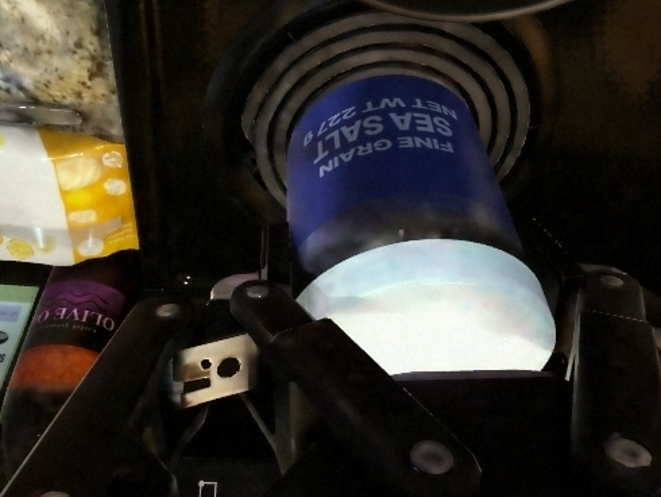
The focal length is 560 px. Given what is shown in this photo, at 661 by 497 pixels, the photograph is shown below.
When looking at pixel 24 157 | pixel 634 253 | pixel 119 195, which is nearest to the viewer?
pixel 24 157

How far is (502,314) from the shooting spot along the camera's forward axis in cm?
12.7

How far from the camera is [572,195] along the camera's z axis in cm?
43.5

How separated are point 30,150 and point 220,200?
0.445 feet

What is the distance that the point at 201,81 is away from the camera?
1.120 feet

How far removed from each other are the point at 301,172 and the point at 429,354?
6.3cm

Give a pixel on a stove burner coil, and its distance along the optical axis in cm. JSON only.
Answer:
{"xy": [300, 45], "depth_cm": 31.7}

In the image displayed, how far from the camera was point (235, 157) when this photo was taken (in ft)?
1.28

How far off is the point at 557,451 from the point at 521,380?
1.7cm

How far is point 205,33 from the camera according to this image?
0.32 m

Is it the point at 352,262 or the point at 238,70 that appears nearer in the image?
the point at 352,262

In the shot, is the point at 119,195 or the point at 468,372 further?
the point at 119,195

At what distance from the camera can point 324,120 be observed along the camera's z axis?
0.547 feet

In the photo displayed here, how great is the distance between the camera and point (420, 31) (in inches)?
12.48

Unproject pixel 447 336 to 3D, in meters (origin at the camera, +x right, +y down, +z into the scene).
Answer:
(0.027, 0.020, 0.132)

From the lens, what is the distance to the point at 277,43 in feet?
1.14

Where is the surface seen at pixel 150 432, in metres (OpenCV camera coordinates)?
(-0.031, 0.032, 0.097)

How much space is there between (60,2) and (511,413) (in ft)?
1.25
